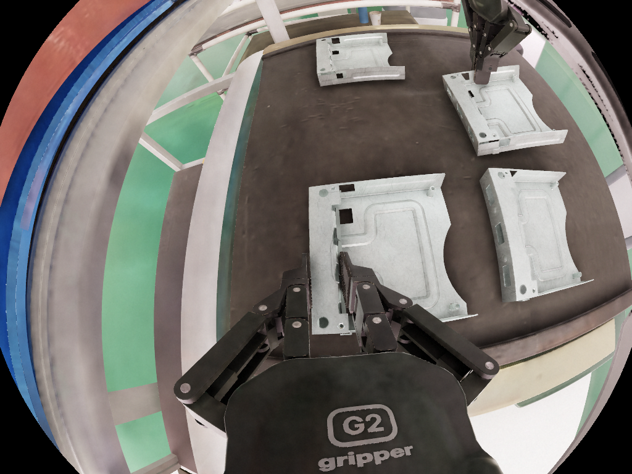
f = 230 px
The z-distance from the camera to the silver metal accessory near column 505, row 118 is 17.0 cm.
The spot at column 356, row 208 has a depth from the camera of 19.3 cm.
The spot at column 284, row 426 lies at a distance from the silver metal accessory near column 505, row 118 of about 30.7 cm.
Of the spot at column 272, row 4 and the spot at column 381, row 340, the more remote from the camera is the spot at column 272, row 4.
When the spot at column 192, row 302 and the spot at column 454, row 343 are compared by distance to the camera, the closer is the spot at column 454, row 343.
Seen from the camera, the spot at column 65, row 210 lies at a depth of 5.5 cm.
